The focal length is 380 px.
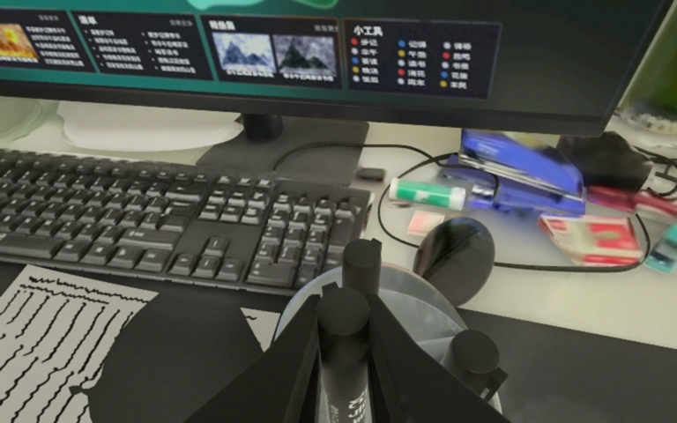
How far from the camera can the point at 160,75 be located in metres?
0.315

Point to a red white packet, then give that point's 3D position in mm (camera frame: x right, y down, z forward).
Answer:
[576, 238], at (197, 22, 313)

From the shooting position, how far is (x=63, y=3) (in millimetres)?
286

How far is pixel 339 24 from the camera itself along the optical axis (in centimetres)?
26.5

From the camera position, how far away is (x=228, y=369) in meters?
0.250

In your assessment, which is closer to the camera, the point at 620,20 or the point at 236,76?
the point at 620,20

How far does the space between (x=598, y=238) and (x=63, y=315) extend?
0.423 meters

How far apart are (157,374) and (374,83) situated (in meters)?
0.256

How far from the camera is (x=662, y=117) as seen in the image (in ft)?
1.406

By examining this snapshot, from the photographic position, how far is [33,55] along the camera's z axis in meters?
0.321

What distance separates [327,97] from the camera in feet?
1.000

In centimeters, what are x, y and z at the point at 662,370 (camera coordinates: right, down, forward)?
(21.2, 10.4, 24.7)

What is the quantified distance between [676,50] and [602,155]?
15.2 cm

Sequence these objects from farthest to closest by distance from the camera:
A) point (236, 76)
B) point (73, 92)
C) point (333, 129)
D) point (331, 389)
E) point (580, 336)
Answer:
point (333, 129) > point (73, 92) > point (236, 76) > point (580, 336) > point (331, 389)

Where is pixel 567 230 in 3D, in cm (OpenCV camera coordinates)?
(19.3, 1.6, 32.0)

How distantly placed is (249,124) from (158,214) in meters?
0.142

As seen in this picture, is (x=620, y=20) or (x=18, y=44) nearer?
(x=620, y=20)

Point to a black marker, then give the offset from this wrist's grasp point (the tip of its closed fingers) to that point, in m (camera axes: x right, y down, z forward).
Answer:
[338,352], offset (-0.001, 0.007, -0.017)

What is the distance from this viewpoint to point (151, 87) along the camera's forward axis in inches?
12.78
